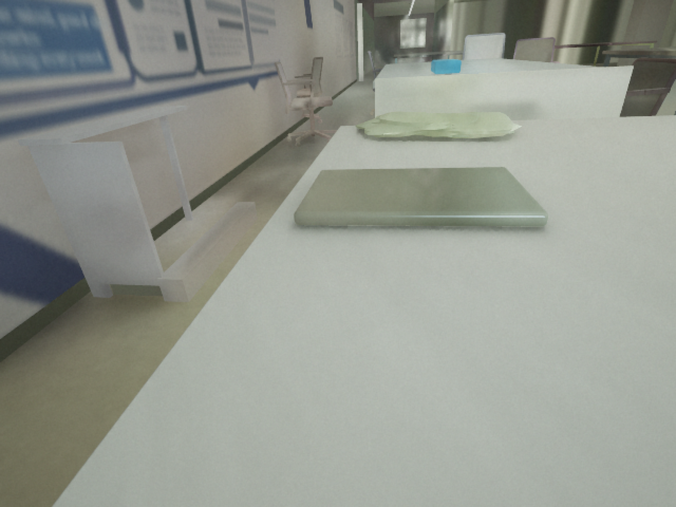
checking depth order, the pale green cloth at (x=492, y=126) or the flat grey-green slab at (x=446, y=189) nearer the camera?
A) the pale green cloth
B) the flat grey-green slab
B
How much further away from here is the surface at (x=391, y=231) than the surface at (x=618, y=308)?
A) 98 millimetres
B) 161 millimetres
A
Find the depth of the surface at (x=566, y=138).
A) 538 millimetres
B) 112 millimetres
C) 189 millimetres
D) 319 millimetres
A
Distance of the pale green cloth at (x=492, y=126) relative to the surface at (x=552, y=279)?
A) 787 millimetres
B) 210 millimetres
C) 406 millimetres
D) 108 millimetres
C
distance the surface at (x=566, y=138) and the flat grey-green slab at (x=446, y=189)
A) 607 millimetres
B) 175 millimetres
C) 326 millimetres
D) 94 millimetres
C
The surface at (x=260, y=367) closer than 200 millimetres to the lens?
A) Yes
B) No
A
For this image, determine the depth of the surface at (x=552, y=279).
A) 224 millimetres
B) 144 millimetres
A
Report the depth value at the surface at (x=338, y=304).
A) 467 millimetres
B) 44 millimetres
C) 97 millimetres
D) 213 millimetres
D
